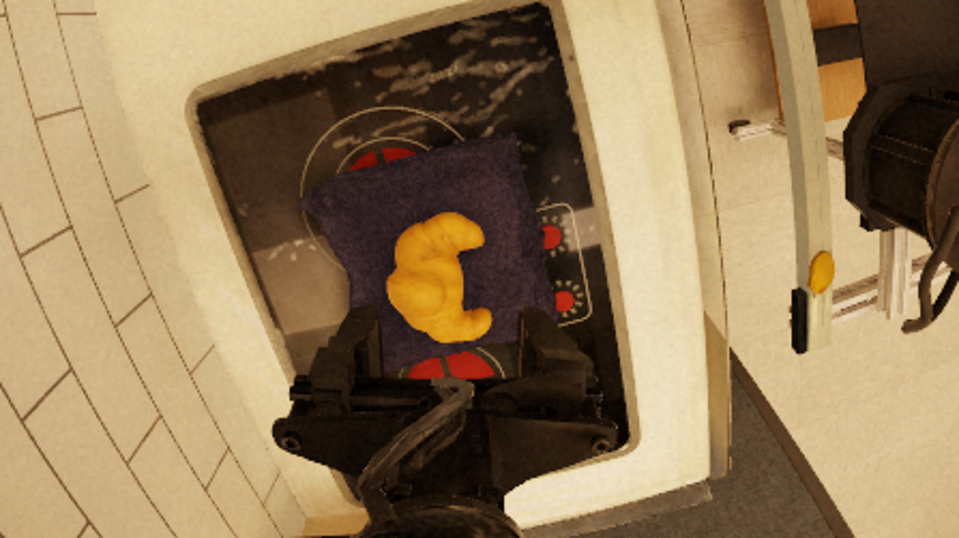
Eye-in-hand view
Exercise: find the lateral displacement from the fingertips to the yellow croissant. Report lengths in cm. The side-to-side move that centers the gripper on the yellow croissant is 0.8 cm to the left.
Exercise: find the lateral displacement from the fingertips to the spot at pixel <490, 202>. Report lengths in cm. The side-to-side move that centers the gripper on the spot at pixel <490, 202> is 1.9 cm to the right.
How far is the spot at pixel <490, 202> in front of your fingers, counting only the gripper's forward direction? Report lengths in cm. The fingertips would come level with the spot at pixel <490, 202> after a forward move of 5.8 cm.
